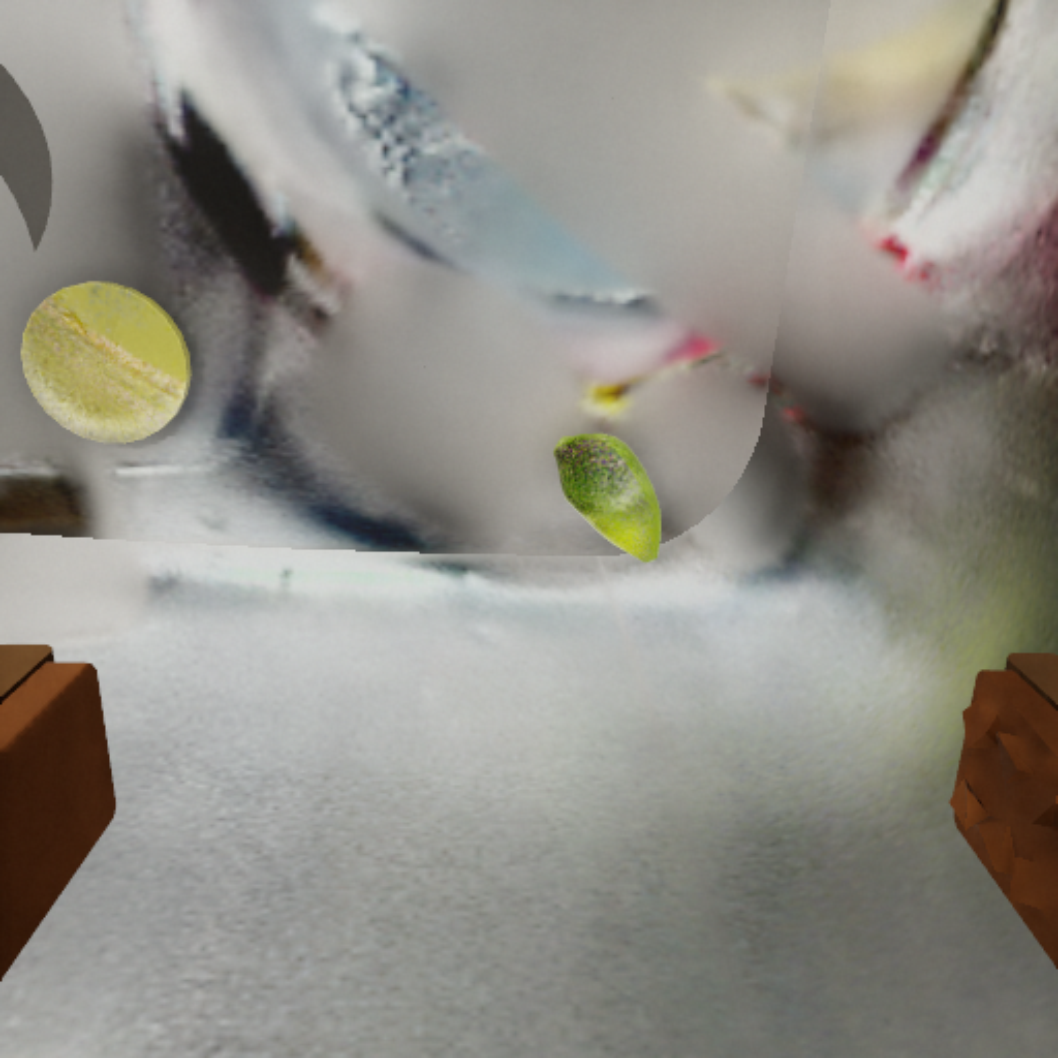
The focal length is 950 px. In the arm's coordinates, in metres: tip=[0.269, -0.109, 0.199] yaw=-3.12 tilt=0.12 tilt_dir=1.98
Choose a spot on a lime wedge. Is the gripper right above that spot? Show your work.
Lime wedge: at (629, 490)
Where the gripper would land: (494, 274)
Gap right in the picture ≈ 0.035 m
Gap up in the picture ≈ -0.052 m
Picture right, in the arm's axes = (cos(yaw), sin(yaw)) = (cos(-3.12), sin(-3.12)) = (-1.000, -0.022)
Picture up, in the arm's axes = (-sin(yaw), cos(yaw)) = (0.022, -1.000)
Move = gap right · picture right + gap up · picture up = 0.035 · (-1.000, -0.022) + (-0.052) · (0.022, -1.000) = (-0.036, 0.051) m
Goal = tip + move = (0.269, -0.109) + (-0.036, 0.051) = (0.233, -0.058) m
Length of the move = √((-0.036)² + 0.051²) = 0.062 m
Lined up (within 0.02 m)? 0.062 ≥ 0.02, so no
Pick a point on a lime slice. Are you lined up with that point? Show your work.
Lime slice: at (116, 387)
Where the gripper would land: (494, 274)
Gap right in the picture ≈ -0.101 m
Gap up in the picture ≈ -0.029 m
Picture right, in the arm's axes = (cos(yaw), sin(yaw)) = (cos(-3.12), sin(-3.12)) = (-1.000, -0.022)
Picture up, in the arm's axes = (-sin(yaw), cos(yaw)) = (0.022, -1.000)
Move = gap right · picture right + gap up · picture up = -0.101 · (-1.000, -0.022) + (-0.029) · (0.022, -1.000) = (0.100, 0.031) m
Goal = tip + move = (0.269, -0.109) + (0.100, 0.031) = (0.369, -0.078) m
Length of the move = √(0.100² + 0.031²) = 0.105 m
Lined up (within 0.02 m)? 0.105 ≥ 0.02, so no
